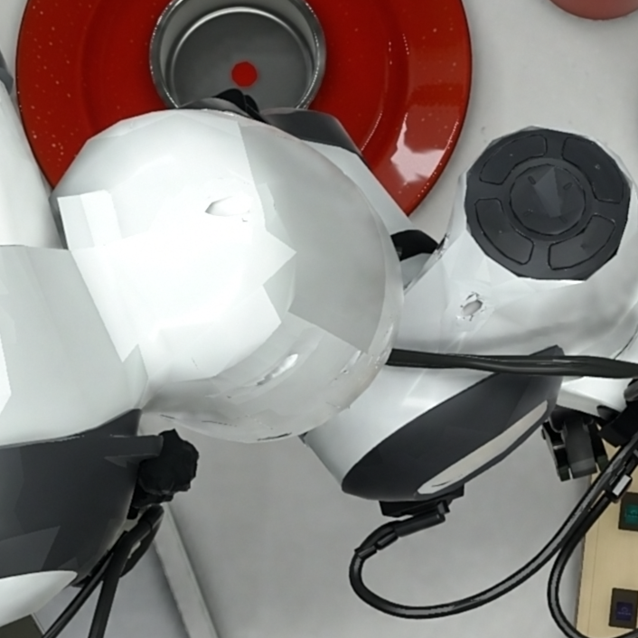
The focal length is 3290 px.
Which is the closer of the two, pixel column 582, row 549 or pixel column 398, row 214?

Pixel column 398, row 214

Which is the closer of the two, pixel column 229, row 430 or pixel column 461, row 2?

Pixel column 229, row 430

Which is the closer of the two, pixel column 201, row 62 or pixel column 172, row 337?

Pixel column 172, row 337

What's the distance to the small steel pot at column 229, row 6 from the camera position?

Approximately 188 cm

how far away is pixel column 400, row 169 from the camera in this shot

Approximately 184 cm

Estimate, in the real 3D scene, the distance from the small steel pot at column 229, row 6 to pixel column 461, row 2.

Approximately 13 cm

